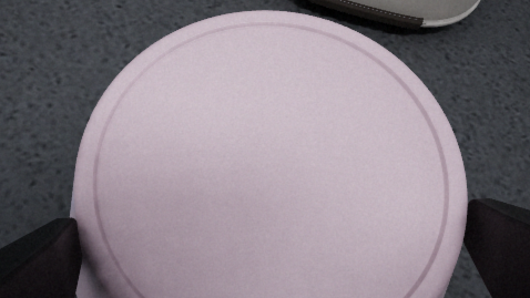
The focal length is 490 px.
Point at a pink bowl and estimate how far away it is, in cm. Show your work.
Pixel: (250, 199)
Endpoints: (77, 151), (446, 287)
Size in pixels = sqrt((446 - 77)^2 + (287 - 151)^2) = 393 px
True size ≈ 8.3 cm
Distance = focal length * true size / size in pixels = 490 * 8.3 / 393 = 10.3 cm
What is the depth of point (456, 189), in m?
0.105
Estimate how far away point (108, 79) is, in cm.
23.4
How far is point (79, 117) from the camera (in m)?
0.224
